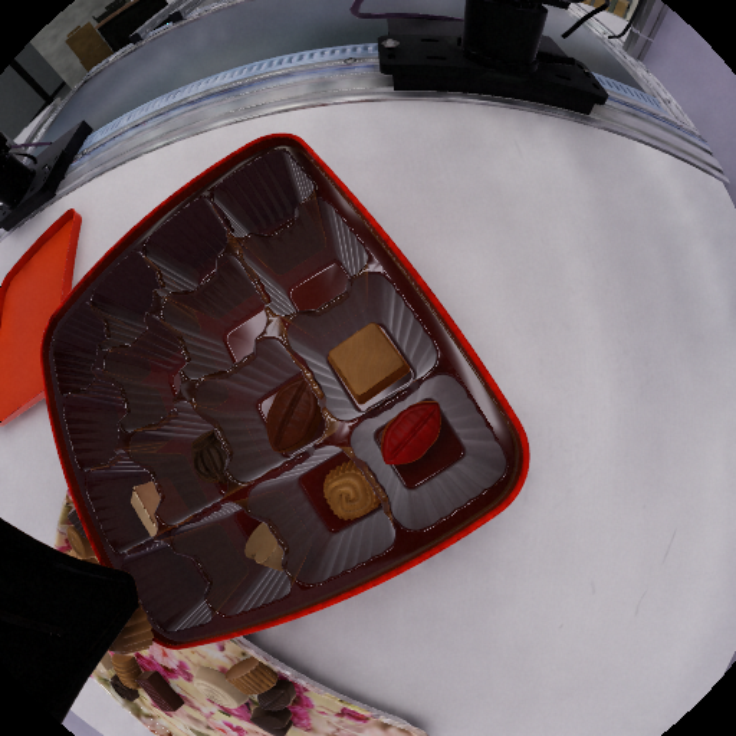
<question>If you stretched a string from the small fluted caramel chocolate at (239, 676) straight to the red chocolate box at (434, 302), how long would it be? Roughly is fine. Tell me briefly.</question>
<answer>21 centimetres or so.</answer>
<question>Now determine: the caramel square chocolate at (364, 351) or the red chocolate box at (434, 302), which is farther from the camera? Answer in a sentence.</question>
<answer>The caramel square chocolate lies farther out.</answer>
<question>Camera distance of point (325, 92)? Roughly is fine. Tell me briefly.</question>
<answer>Roughly 20 centimetres.</answer>
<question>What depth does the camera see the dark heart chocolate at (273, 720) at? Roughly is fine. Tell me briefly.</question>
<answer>Depth: 11 centimetres.</answer>
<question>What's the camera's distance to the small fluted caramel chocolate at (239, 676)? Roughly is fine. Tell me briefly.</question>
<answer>Estimated at 11 centimetres.</answer>
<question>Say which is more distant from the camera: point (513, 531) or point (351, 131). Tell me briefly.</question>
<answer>Looks like point (351, 131).</answer>
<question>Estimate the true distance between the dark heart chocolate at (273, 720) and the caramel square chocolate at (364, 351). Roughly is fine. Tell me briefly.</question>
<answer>Best guess: 23 centimetres.</answer>
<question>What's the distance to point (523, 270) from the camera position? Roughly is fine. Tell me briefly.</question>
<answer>16 centimetres.</answer>
